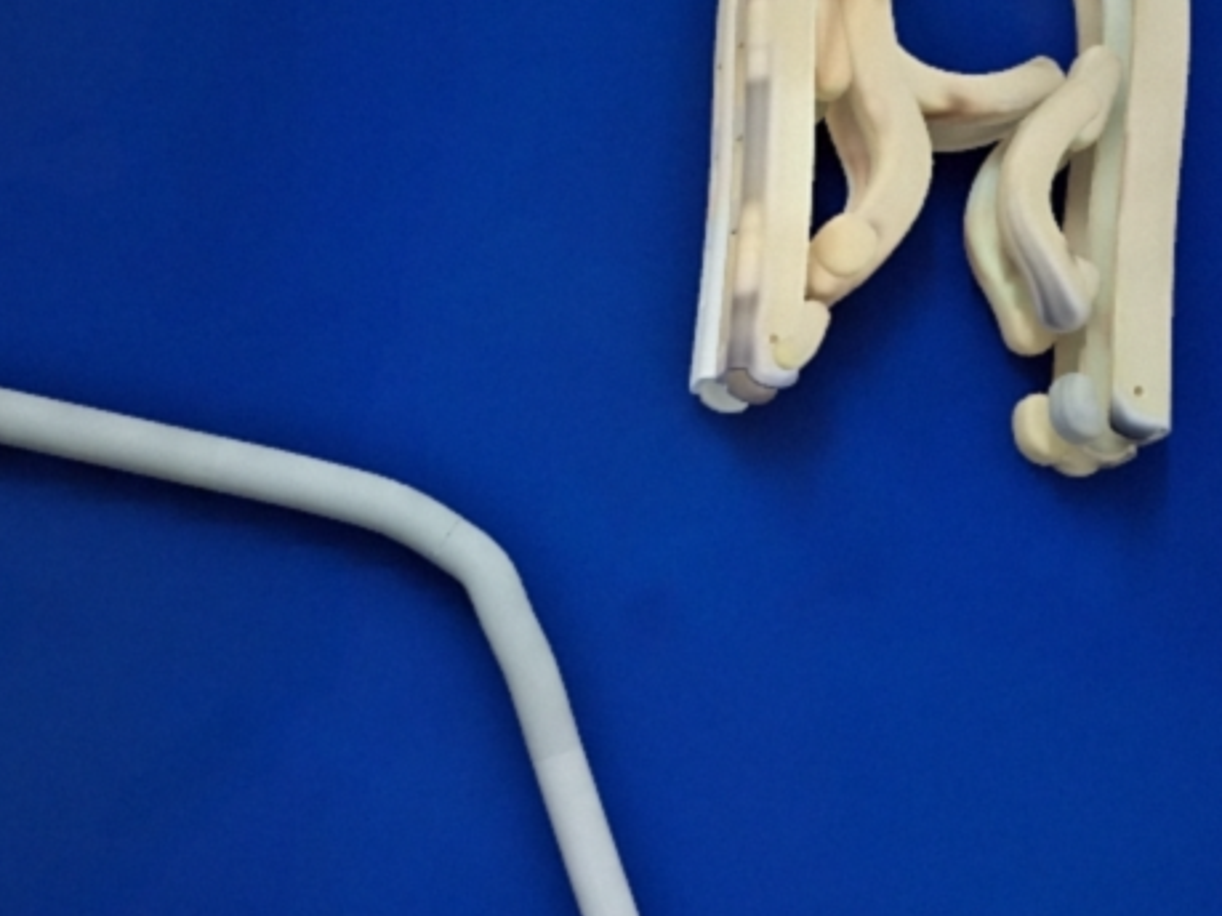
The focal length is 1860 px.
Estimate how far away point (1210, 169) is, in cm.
30.7
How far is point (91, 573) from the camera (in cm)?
27.3
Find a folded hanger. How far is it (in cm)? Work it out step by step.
Pixel: (786, 54)
Endpoints: (735, 59), (1187, 86)
Size in pixels = sqrt((1187 - 735)^2 + (86 - 59)^2) = 453 px
Actual size: about 7.1 cm
Depth = focal length * actual size / size in pixels = 1860 * 7.1 / 453 = 29.2 cm
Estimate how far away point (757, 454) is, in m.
0.288
